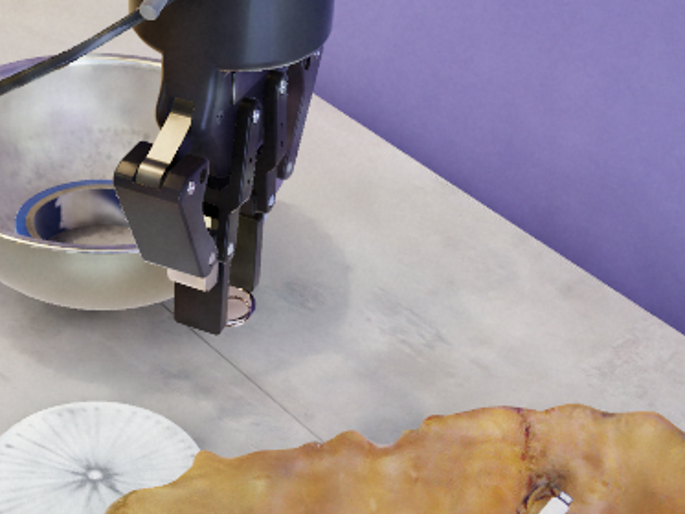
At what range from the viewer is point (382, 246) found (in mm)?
836

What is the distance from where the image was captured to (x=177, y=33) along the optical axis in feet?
1.618

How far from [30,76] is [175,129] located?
2.68 inches

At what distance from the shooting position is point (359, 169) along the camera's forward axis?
90.2 cm

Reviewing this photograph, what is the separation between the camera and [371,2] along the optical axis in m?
0.912

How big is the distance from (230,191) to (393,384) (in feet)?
0.745

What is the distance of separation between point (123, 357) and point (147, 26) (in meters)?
0.268

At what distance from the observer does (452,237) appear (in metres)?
0.851

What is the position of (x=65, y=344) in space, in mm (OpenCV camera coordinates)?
(-144, 45, 734)

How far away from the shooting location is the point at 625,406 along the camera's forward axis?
0.741 metres

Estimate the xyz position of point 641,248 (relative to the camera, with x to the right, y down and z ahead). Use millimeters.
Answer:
(170, -4, 820)

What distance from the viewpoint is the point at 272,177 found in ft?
1.903

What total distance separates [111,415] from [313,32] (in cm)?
25.5

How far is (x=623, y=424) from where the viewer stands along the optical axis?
0.664 meters

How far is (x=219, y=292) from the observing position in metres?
0.569

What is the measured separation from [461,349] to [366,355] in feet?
0.173

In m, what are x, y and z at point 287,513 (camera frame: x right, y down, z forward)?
(-0.024, 0.110, 0.610)
